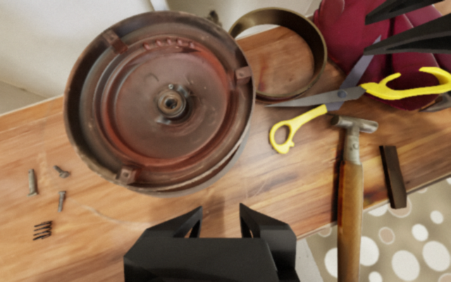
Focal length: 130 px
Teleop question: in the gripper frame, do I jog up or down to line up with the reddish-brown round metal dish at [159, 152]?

Up.

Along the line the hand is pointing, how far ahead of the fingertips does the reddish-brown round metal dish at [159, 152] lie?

0.041 meters.

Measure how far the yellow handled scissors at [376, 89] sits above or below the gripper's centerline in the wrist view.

Up: 0.151 meters.

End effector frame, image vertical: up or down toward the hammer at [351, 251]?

Down.

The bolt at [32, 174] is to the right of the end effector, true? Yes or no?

No.

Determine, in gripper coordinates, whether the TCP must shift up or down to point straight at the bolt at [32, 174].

Up.

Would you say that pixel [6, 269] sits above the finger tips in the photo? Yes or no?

No.

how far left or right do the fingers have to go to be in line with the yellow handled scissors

Right: 0.237 meters.

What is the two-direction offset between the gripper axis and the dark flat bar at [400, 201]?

Right: 0.276 meters, then down: 0.022 meters.

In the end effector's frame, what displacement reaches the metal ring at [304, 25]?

Right: 0.152 meters, then up: 0.281 meters, then forward: 0.124 meters.

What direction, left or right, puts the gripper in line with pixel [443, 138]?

Right.

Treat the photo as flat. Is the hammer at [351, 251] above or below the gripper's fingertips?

Below.

